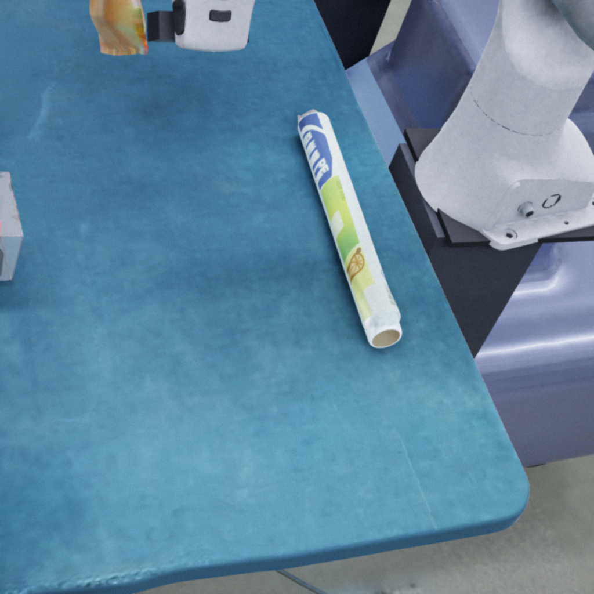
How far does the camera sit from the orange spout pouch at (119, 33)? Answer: Close to 4.9 ft.
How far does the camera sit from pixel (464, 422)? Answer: Close to 4.8 ft.
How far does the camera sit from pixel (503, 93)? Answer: Close to 5.0 ft.
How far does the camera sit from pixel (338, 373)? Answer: Close to 4.8 ft.
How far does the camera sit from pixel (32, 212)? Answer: Close to 4.9 ft.
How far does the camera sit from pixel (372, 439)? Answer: Close to 4.7 ft.
